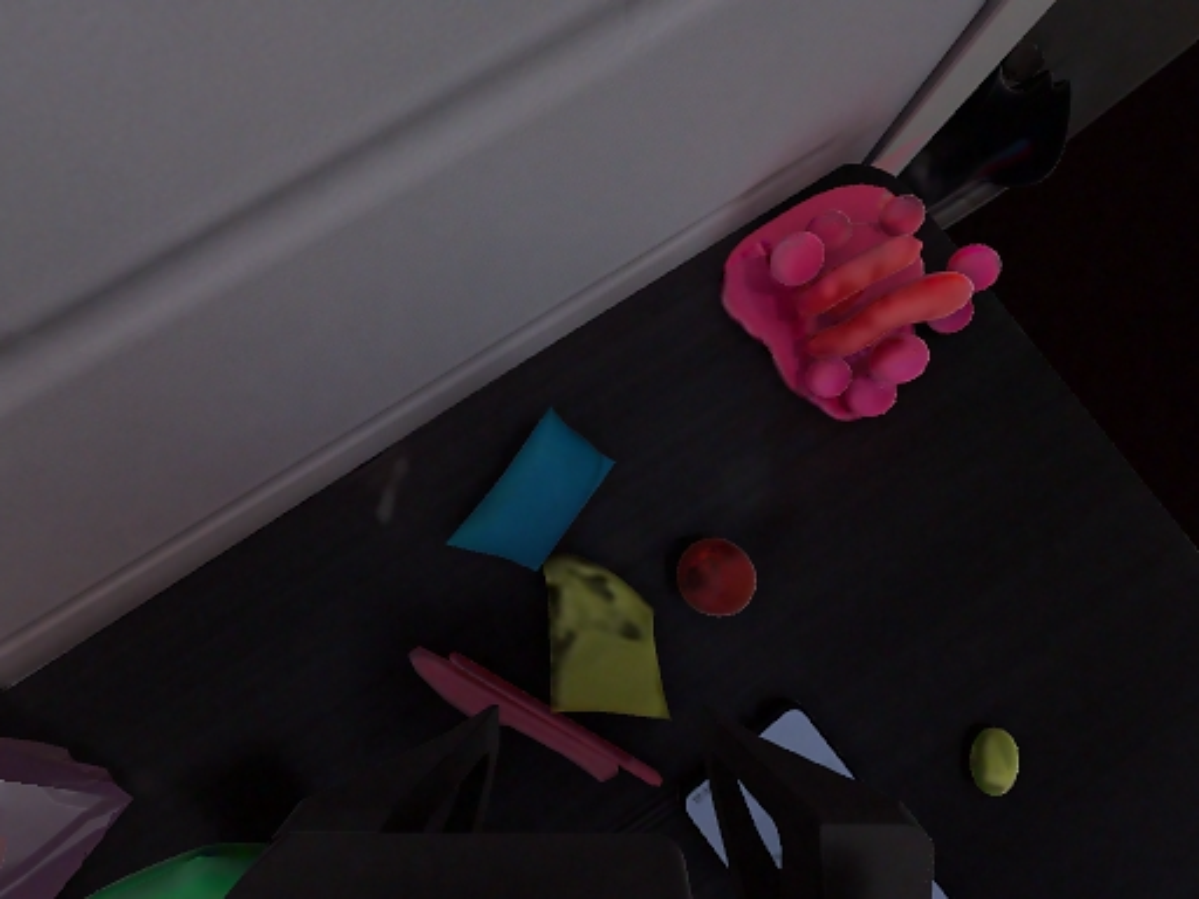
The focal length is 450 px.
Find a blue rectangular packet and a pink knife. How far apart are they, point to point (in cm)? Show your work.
Blue rectangular packet: at (537, 513), depth ≈ 17.9 cm
Pink knife: at (453, 687), depth ≈ 20.1 cm
Difference across the image ≈ 9.0 cm
Depth difference = 20.1 − 17.9 = 2.2 cm
Straight-line distance = √(difference across the image² + depth difference²) = √(9.0² + 2.2²) = 9.3 cm
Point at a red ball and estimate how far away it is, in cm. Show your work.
Position in the image: (722, 586)
Edges: (688, 550), (744, 606)
Size in the image = √((744 − 688)² + (606 − 550)²) = 79 px
True size ≈ 3.1 cm
Depth = focal length × true size / size in the image = 450 × 3.1 / 79 = 17.7 cm
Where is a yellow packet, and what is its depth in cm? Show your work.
Position in the image: (607, 642)
Edges: (603, 566), (611, 711)
Size in the image = √((611 − 603)² + (711 − 566)²) = 145 px
True size ≈ 5.9 cm
Depth = focal length × true size / size in the image = 450 × 5.9 / 145 = 18.3 cm
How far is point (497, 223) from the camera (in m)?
0.122
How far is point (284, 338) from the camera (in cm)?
11.5
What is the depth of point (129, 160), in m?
0.066
